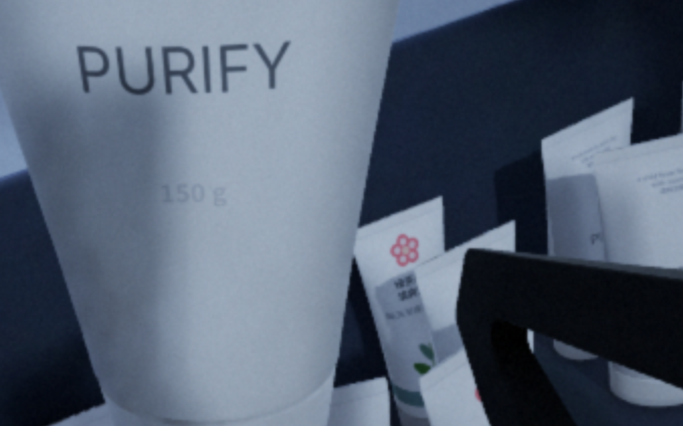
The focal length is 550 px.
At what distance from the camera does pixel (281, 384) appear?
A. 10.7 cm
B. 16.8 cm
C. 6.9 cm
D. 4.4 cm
A. 10.7 cm
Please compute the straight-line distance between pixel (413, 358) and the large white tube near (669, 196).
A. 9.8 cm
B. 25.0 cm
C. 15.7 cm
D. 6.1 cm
C. 15.7 cm
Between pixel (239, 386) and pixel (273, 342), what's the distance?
1.2 cm.
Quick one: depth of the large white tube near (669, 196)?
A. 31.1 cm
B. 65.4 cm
A. 31.1 cm
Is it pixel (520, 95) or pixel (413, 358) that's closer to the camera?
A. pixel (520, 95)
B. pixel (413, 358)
B. pixel (413, 358)
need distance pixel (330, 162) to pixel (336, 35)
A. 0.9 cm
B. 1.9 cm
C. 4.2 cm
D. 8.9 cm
B. 1.9 cm
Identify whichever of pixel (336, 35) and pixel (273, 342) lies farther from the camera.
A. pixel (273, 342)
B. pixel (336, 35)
A. pixel (273, 342)
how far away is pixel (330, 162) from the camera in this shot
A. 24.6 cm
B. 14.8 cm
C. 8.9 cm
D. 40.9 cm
C. 8.9 cm
